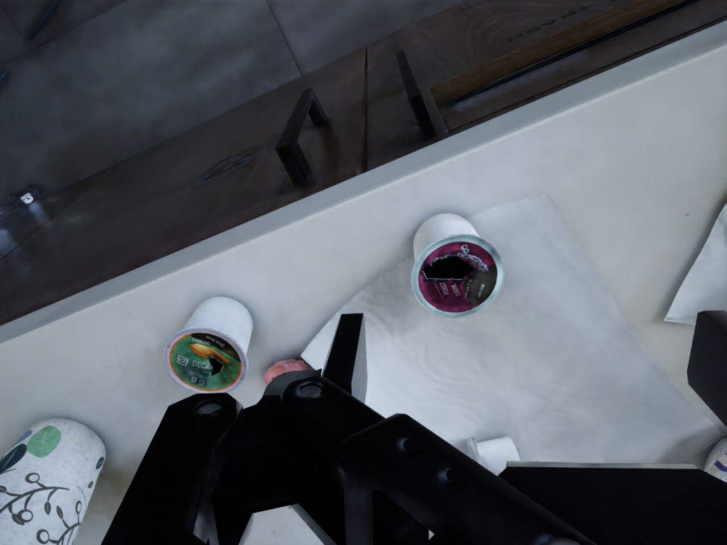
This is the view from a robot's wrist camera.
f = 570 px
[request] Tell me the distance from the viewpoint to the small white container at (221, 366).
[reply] Approximately 34.6cm.
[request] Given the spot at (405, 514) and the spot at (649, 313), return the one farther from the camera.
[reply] The spot at (649, 313).
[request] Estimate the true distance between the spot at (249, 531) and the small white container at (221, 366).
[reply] Approximately 24.3cm.
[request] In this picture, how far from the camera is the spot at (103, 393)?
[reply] Approximately 40.8cm.
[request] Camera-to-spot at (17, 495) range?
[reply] Approximately 35.1cm.
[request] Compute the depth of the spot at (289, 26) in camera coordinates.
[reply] Approximately 109.0cm.
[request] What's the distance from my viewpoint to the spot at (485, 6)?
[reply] Approximately 81.9cm.
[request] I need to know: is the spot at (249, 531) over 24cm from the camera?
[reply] No.
